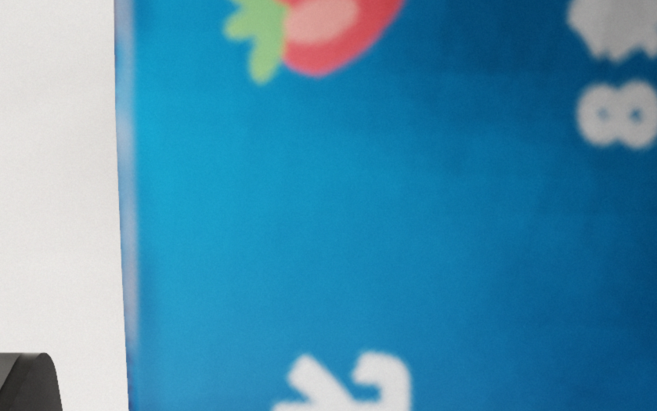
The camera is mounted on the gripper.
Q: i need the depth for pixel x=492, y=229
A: 84 mm
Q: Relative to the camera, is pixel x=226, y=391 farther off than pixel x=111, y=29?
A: no
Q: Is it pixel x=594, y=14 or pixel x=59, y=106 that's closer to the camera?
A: pixel x=594, y=14
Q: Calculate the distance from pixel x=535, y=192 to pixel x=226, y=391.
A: 29 mm
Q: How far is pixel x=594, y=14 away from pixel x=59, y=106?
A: 150 mm
